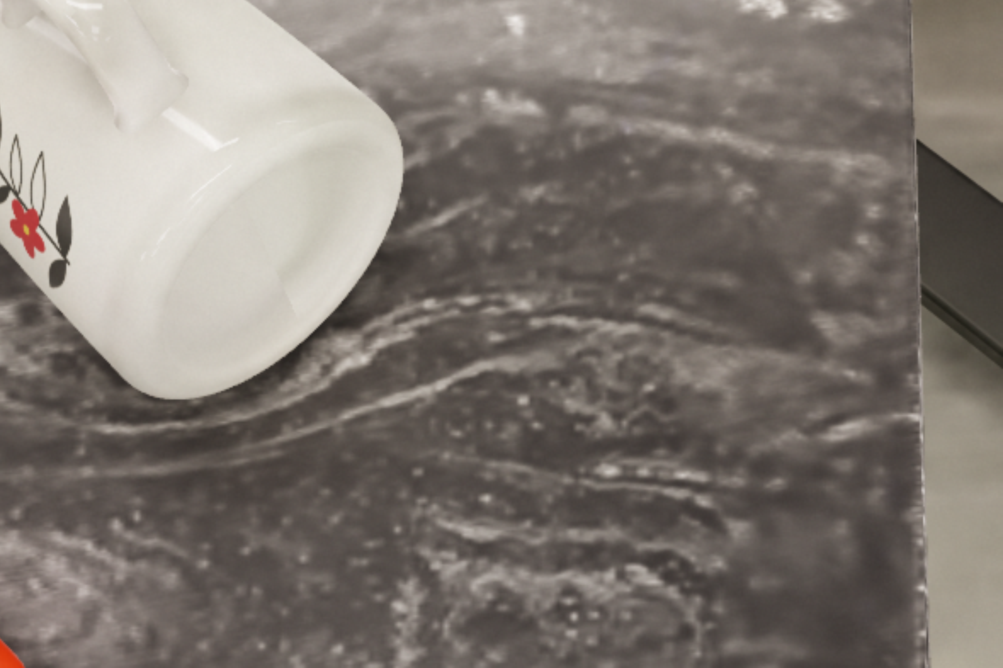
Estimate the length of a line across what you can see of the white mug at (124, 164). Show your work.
True span ≈ 9.5 cm
Endpoints: (32, 280), (253, 5)
Span in pixels = √((253 − 32)² + (280 − 5)²) = 353 px
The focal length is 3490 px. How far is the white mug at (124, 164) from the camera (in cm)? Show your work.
Distance from the camera = focal length × true span / span in pixels = 3490 × 9.5 / 353 = 93.9 cm
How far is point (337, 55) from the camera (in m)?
1.019
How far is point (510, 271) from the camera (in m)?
0.980
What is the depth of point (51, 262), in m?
0.926
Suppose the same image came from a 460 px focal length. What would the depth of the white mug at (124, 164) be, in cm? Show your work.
Distance from the camera = focal length × true span / span in pixels = 460 × 9.5 / 353 = 12.4 cm
